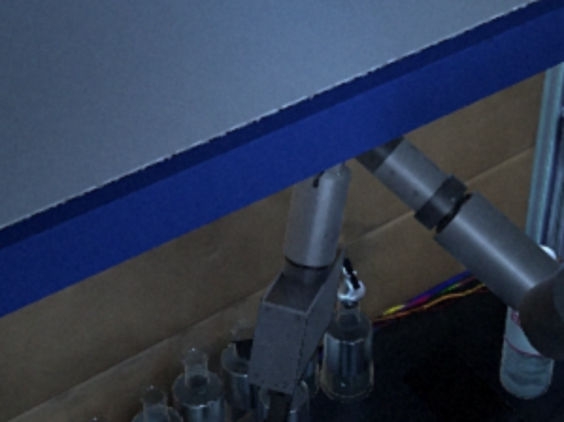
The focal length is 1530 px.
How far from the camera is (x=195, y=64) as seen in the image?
0.980 meters

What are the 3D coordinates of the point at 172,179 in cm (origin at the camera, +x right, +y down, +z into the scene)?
(-6.4, -1.8, 90.2)

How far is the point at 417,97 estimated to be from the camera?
3.239 ft

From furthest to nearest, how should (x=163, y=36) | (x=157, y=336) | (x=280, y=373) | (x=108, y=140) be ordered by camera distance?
(x=157, y=336) > (x=280, y=373) > (x=163, y=36) > (x=108, y=140)

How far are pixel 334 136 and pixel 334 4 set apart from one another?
0.111 meters

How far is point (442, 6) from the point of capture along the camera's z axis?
1.023m

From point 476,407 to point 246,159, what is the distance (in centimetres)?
92.9

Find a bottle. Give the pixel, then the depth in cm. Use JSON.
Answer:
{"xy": [342, 358], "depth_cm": 175.6}

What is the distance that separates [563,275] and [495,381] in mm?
1084

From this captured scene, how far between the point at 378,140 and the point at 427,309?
3.086 feet

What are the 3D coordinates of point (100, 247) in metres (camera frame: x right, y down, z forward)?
(-0.105, 0.022, 0.901)

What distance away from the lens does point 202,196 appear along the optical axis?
0.926 meters

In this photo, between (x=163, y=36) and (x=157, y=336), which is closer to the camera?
(x=163, y=36)

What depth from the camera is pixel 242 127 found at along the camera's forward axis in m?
0.937

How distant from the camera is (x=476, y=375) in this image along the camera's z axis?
182.0 centimetres

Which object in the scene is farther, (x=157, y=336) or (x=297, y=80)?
(x=157, y=336)

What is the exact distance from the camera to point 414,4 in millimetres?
1025

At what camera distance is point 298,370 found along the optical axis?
4.489ft
